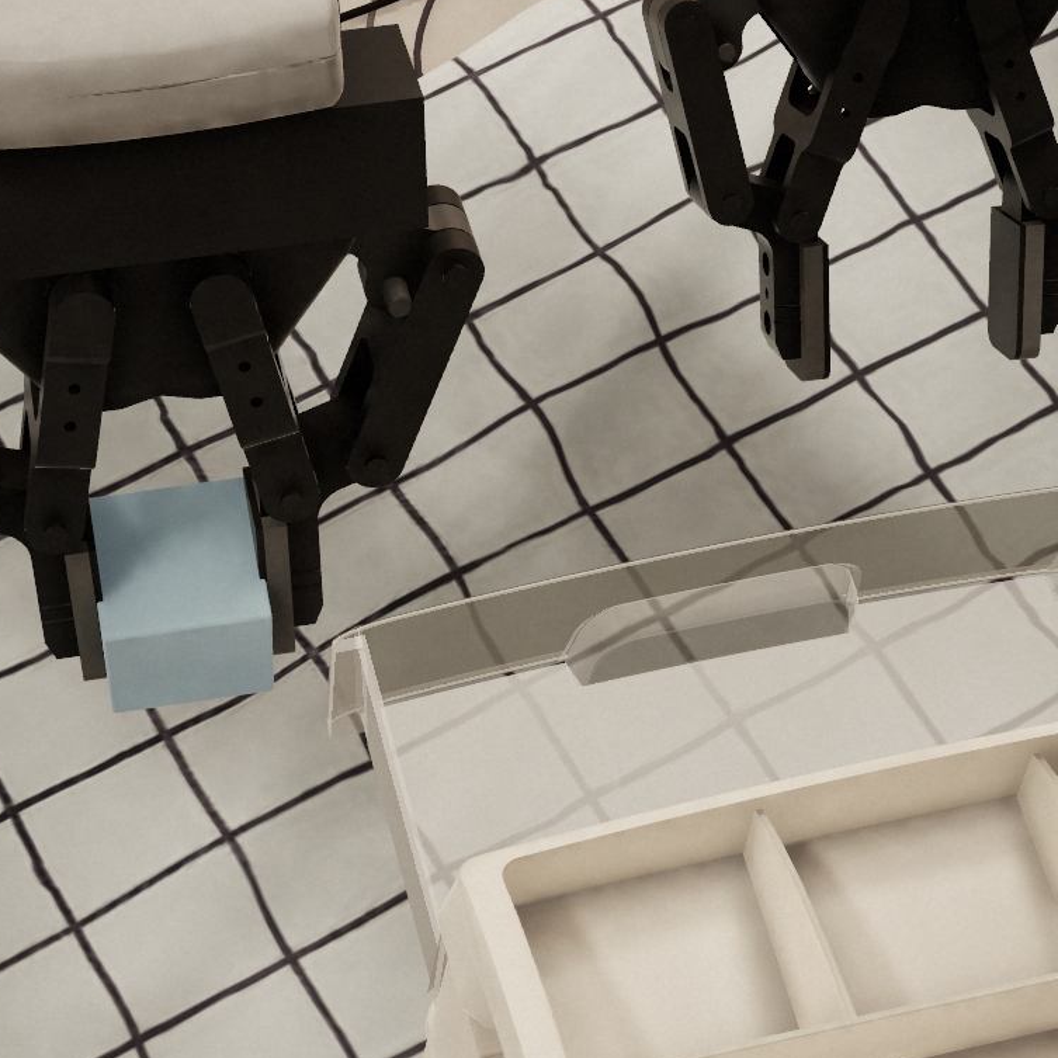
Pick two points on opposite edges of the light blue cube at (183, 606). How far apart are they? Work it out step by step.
Actual size ≈ 4.8 cm
Edge pixels: (166, 487), (197, 701)
Apparent size = √((197 - 166)² + (701 - 487)²) = 216 px
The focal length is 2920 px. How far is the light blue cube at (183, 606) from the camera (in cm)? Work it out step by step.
Depth = focal length × actual size / apparent size = 2920 × 4.8 / 216 = 64.9 cm
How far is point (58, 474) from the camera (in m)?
0.590
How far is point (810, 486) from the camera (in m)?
0.866
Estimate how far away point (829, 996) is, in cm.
56.3
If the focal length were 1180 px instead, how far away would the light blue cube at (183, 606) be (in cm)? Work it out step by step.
Depth = focal length × actual size / apparent size = 1180 × 4.8 / 216 = 26.2 cm
